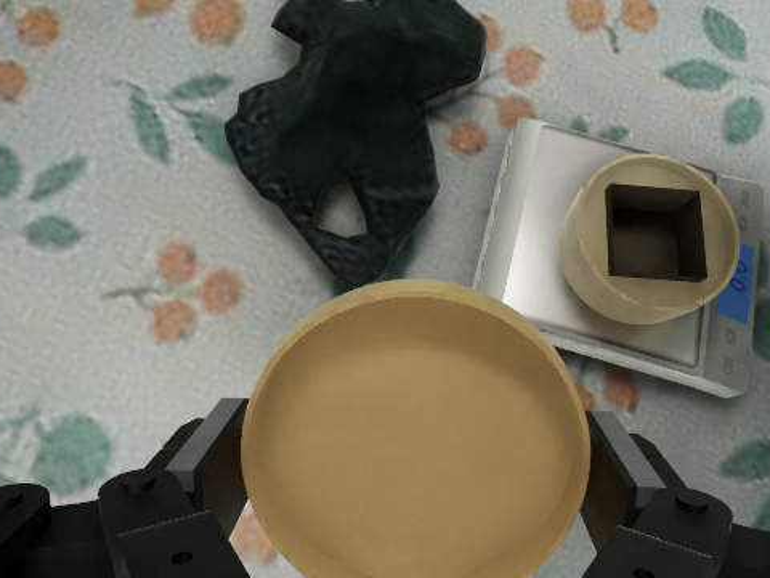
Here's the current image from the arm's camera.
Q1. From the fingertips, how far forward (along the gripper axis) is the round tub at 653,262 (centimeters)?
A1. ~13.7 centimeters

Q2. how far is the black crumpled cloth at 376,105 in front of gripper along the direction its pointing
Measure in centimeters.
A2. ~17.5 centimeters

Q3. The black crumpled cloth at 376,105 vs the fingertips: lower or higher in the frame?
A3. Higher

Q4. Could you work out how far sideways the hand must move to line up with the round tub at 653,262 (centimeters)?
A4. Right by 10.1 centimeters

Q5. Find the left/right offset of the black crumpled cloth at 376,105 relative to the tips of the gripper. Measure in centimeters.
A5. Left by 2.1 centimeters

